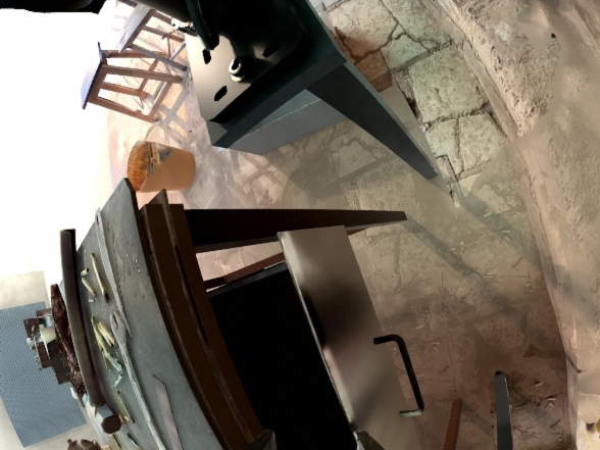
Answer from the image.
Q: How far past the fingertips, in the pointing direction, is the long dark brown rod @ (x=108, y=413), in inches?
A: 7.0 in.
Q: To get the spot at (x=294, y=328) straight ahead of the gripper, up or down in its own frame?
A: Down.
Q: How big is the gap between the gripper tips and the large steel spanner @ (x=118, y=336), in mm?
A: 241 mm.
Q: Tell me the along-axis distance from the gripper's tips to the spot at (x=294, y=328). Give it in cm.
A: 27.2 cm.
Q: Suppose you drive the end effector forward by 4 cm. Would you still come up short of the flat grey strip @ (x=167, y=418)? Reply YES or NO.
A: YES.
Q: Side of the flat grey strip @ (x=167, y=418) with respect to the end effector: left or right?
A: Left.
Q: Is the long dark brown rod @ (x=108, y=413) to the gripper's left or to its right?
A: Left.
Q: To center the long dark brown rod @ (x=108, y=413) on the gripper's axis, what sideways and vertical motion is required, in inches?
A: Left by 13.5 in, then down by 7.1 in.
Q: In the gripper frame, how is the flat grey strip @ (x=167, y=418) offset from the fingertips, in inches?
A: Left by 6.1 in, then down by 3.1 in, then forward by 3.6 in.
